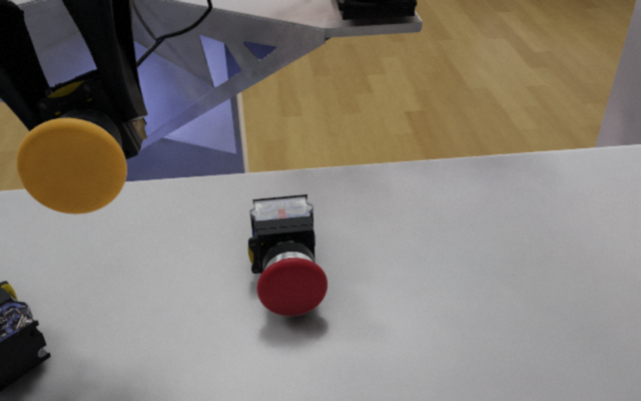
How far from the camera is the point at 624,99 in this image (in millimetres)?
932

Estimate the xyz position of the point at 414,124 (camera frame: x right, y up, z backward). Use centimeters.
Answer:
(29.0, 23.4, -196.3)

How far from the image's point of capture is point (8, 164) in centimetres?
181.3

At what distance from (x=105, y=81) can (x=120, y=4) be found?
0.042 meters

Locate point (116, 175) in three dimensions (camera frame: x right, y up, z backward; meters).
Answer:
(-0.075, 0.009, -0.234)

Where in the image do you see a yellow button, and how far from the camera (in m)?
(71,110), 0.259 m

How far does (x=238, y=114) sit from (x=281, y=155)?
0.743 meters

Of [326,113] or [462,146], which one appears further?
[326,113]

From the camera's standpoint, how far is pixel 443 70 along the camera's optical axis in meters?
2.271

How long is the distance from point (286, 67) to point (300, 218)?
2005 millimetres

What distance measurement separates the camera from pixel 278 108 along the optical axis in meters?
2.060

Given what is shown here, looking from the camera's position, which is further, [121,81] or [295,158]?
[295,158]

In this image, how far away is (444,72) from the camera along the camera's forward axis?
2.258 m

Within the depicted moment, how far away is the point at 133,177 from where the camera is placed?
1135 mm

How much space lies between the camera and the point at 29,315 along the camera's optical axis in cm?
31.4

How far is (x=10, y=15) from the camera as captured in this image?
27.5 cm

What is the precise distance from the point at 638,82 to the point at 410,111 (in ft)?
3.784

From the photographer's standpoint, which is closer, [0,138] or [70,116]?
[70,116]
